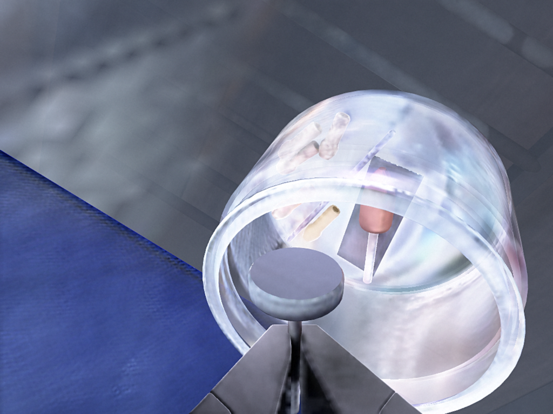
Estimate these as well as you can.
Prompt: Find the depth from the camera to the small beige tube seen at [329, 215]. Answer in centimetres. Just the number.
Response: 13.8

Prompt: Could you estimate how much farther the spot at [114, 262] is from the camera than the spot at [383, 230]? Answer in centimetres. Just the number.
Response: 4.0

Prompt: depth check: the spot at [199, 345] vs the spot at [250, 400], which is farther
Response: spot at [199, 345]

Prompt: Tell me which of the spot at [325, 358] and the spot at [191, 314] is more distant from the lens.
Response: spot at [191, 314]

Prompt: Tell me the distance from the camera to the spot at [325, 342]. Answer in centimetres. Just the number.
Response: 8.8

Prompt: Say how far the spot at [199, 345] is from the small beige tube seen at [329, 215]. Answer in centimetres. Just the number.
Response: 6.9

